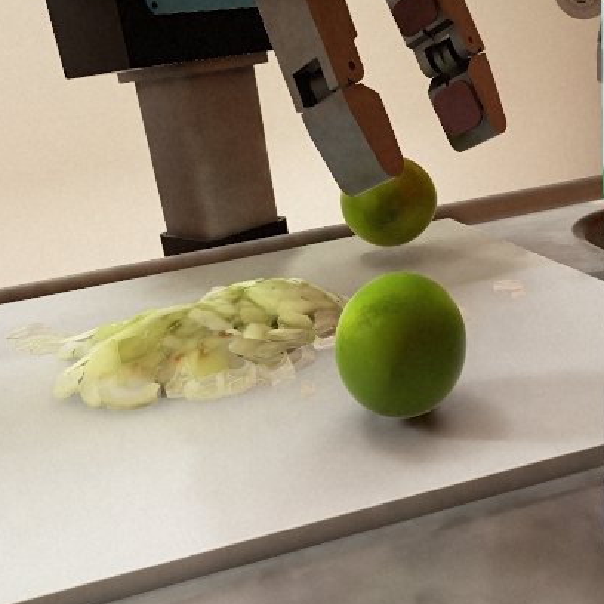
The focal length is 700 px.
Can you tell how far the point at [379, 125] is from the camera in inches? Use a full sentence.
The camera sees the point at [379, 125] at a depth of 14.8 inches.

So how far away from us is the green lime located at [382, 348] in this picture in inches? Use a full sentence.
From the viewpoint of this photo, the green lime located at [382, 348] is 9.6 inches away.

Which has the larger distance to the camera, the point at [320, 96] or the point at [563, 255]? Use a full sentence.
From the camera's viewpoint, the farther of the point at [320, 96] and the point at [563, 255] is the point at [563, 255].

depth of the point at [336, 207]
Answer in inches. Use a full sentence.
The z-distance from the camera to the point at [336, 207] is 88.6 inches.

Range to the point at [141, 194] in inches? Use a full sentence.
Looking through the camera, the point at [141, 194] is about 83.1 inches away.

